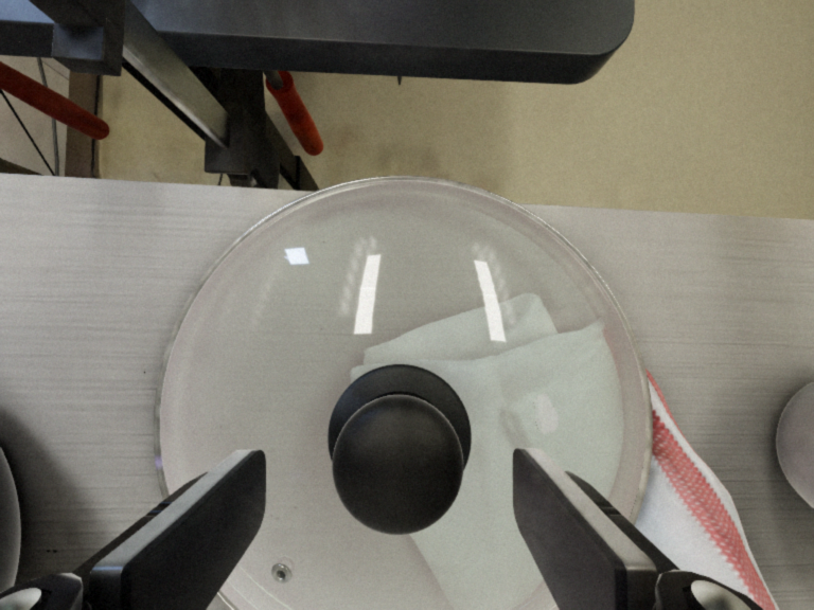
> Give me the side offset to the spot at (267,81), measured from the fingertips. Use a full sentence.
The TCP must translate sideways to align with the spot at (267,81), by 3.8 in left.
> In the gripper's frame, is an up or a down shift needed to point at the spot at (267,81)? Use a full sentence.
To aim directly at the spot at (267,81), the end effector must shift, in its own frame, up.
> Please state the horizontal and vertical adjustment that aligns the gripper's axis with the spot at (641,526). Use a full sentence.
The sideways and vertical offset from the gripper's axis to the spot at (641,526) is 4.8 in right and 2.3 in down.
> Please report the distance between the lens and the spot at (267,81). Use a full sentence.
The z-distance from the camera to the spot at (267,81) is 7.8 in.
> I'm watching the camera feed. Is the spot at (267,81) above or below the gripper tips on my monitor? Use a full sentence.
In the image, the spot at (267,81) is above the gripper tips.
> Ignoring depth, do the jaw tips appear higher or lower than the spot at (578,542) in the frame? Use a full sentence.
The jaw tips are higher in the frame.
